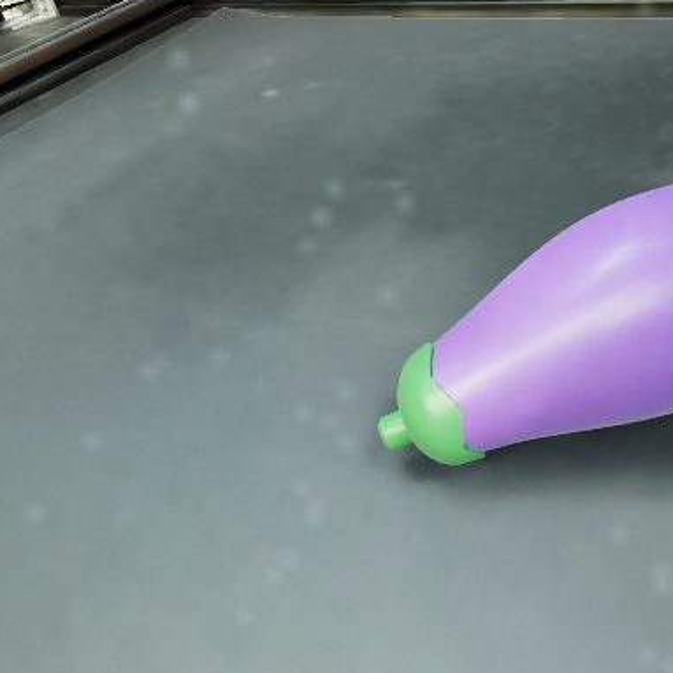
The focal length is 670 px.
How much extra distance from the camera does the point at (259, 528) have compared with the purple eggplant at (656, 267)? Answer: approx. 2.4cm
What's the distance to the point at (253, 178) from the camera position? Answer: approx. 21.8cm
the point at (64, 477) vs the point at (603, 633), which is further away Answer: the point at (64, 477)
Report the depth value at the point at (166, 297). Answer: approx. 17.7cm
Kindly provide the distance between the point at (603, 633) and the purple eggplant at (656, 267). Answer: approx. 5.1cm
